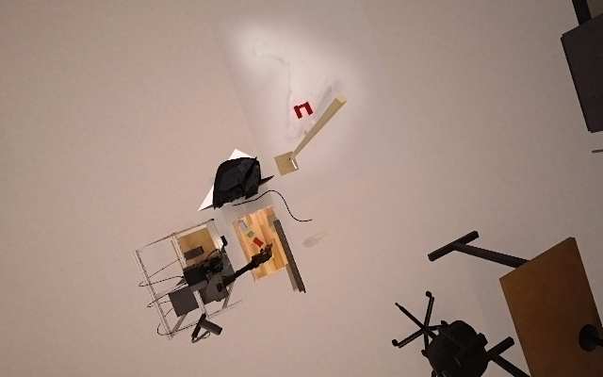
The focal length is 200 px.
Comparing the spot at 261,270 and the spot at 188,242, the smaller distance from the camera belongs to the spot at 261,270.
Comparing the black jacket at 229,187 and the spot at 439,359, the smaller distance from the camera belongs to the black jacket at 229,187.
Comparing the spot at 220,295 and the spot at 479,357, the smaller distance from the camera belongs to the spot at 220,295.
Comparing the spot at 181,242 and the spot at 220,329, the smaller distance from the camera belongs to the spot at 220,329.
